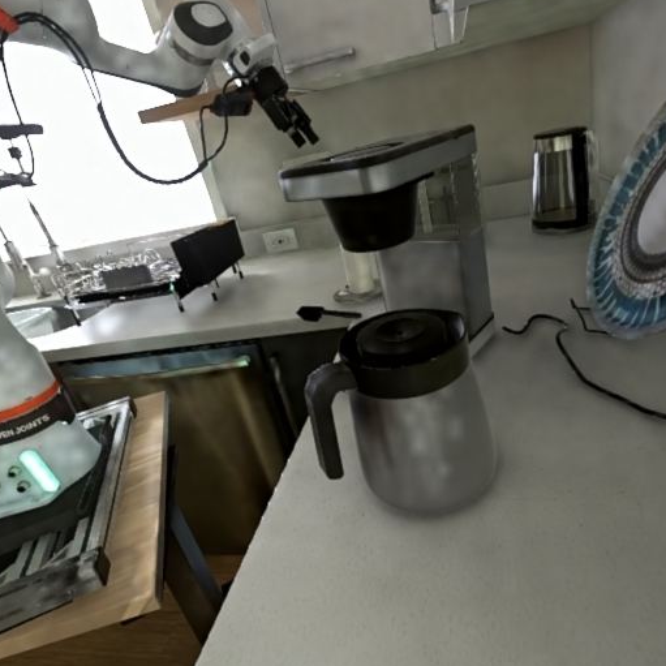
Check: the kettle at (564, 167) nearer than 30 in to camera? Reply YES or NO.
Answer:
NO.
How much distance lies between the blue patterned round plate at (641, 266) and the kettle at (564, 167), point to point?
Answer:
21.8 in.
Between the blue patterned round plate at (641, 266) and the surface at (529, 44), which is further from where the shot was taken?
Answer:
The surface at (529, 44).
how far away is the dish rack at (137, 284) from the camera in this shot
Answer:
51.5 in.
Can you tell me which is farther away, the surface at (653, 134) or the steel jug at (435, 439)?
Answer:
The surface at (653, 134).
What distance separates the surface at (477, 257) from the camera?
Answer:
26.9 in.
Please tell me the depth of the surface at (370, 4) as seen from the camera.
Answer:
39.9 in.
